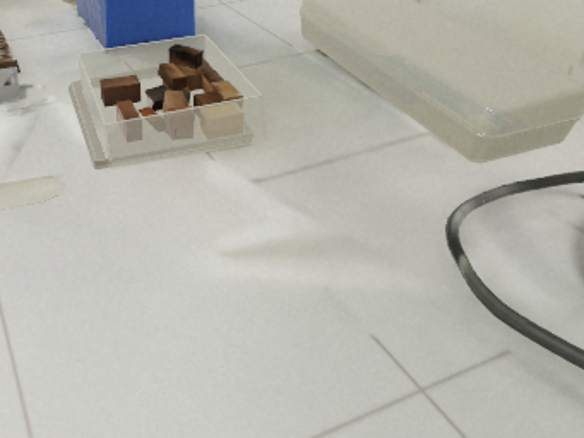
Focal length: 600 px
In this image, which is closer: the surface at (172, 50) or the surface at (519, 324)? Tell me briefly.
The surface at (519, 324) is nearer.
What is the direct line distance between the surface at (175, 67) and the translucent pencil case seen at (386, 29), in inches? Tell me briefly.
Somewhere around 7.0 inches.
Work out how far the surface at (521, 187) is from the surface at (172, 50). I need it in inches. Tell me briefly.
Approximately 10.4 inches.
